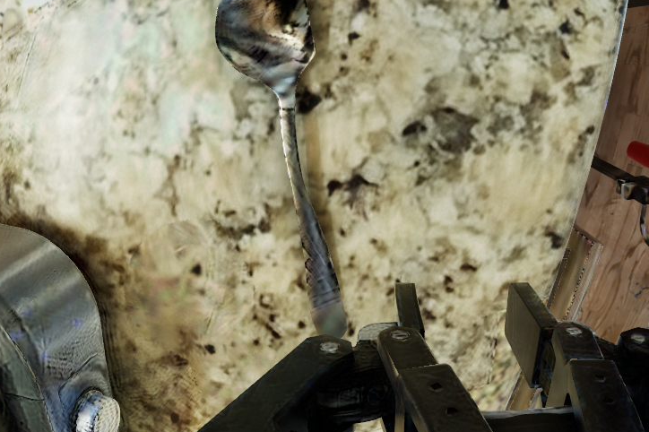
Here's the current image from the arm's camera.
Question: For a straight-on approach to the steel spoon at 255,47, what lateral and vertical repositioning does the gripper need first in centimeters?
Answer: Just 8.6 cm to the left and 9.9 cm up.

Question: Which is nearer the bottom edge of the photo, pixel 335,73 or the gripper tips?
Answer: The gripper tips are nearer the bottom of the photo than pixel 335,73.

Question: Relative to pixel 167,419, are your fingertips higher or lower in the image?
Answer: In the image, the fingertips appear higher than pixel 167,419.

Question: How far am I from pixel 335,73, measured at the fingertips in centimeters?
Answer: Distance is 11.8 cm.

